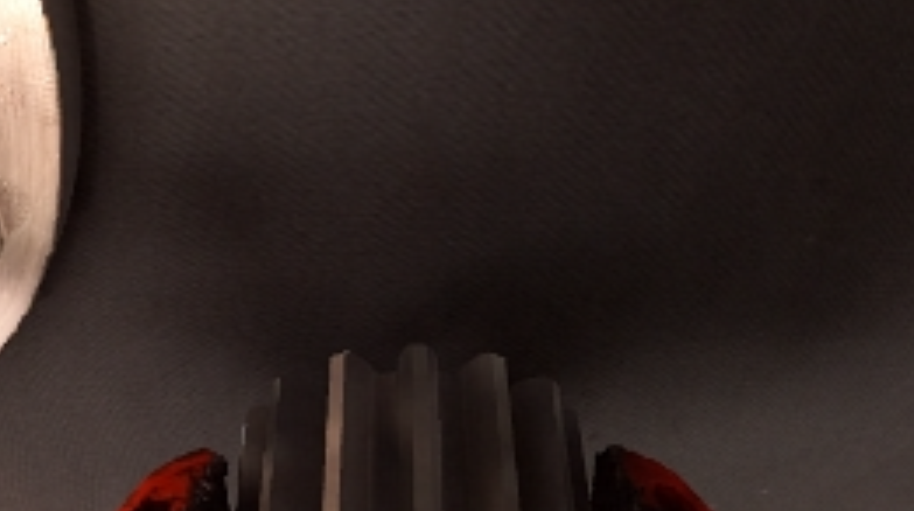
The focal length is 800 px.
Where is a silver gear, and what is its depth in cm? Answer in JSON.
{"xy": [397, 502], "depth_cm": 7.7}
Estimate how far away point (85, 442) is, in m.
0.131
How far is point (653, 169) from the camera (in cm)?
9.4
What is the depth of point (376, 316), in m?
0.110
